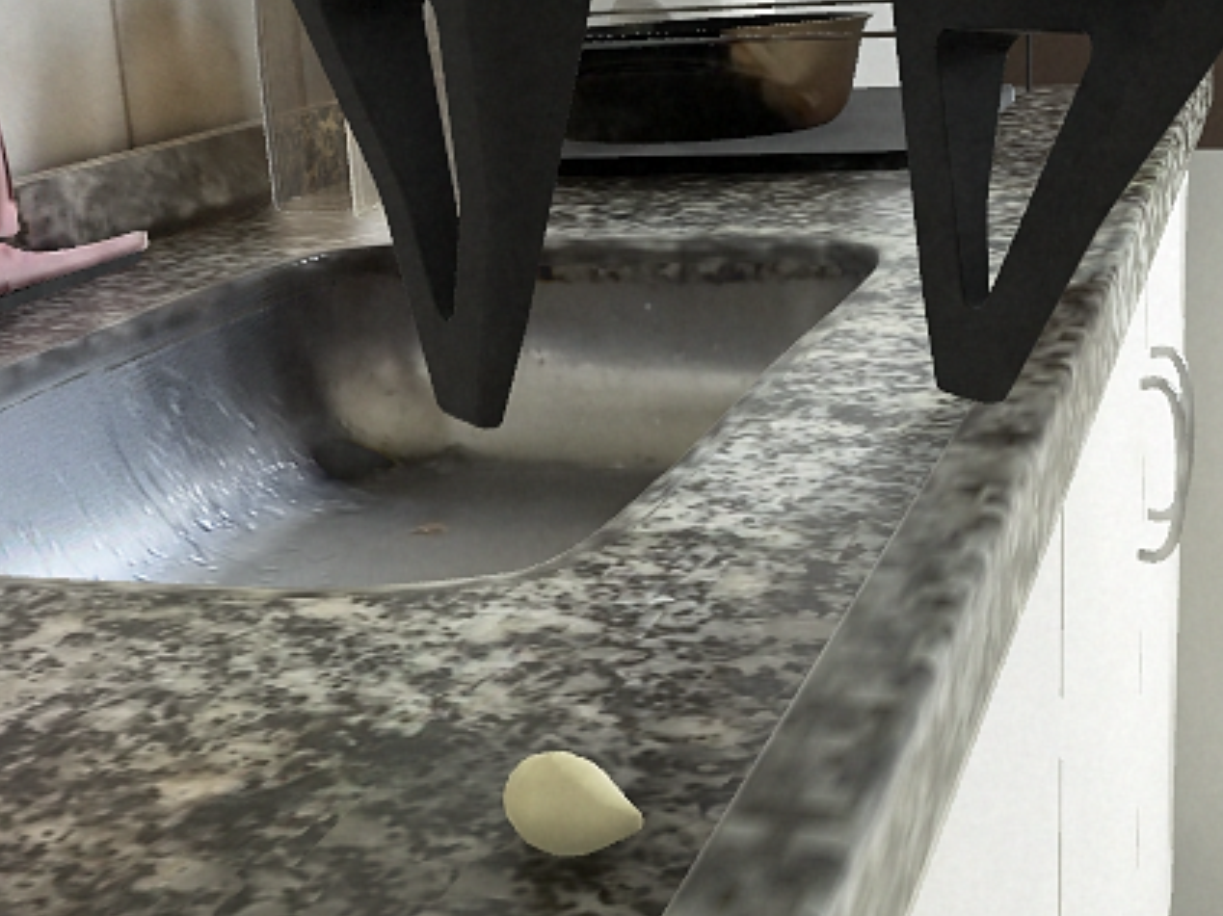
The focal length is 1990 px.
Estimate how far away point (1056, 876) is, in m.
0.837
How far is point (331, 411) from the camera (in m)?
1.100
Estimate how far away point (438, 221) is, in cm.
28.1
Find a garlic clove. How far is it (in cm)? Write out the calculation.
Pixel: (568, 816)
Edge pixels: (523, 761), (601, 846)
Span in the image = sqrt((601 - 523)**2 + (846 - 761)**2) = 115 px
Real span ~ 2.3 cm
Distance = focal length * real span / span in the image = 1990 * 2.3 / 115 = 39.8 cm
